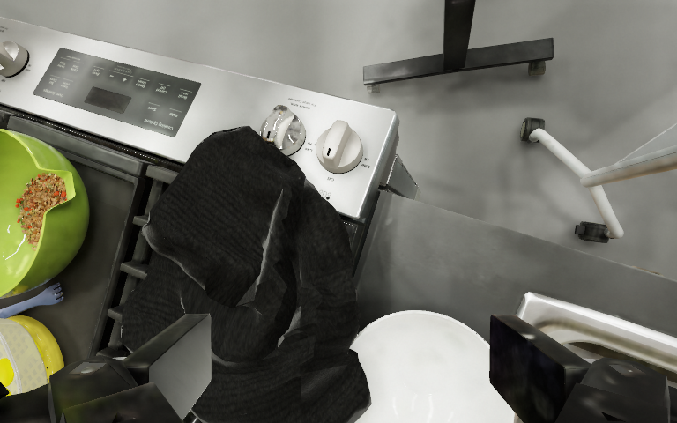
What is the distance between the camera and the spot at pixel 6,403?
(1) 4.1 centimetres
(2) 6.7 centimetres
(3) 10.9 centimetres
(2)
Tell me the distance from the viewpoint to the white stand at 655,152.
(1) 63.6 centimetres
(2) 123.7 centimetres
(1)
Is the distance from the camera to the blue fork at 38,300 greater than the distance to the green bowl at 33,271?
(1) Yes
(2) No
(1)
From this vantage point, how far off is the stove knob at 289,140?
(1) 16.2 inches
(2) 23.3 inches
(1)
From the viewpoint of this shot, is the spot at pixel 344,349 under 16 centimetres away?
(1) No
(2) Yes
(1)
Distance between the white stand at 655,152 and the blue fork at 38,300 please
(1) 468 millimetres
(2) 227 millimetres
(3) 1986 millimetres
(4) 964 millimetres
(4)
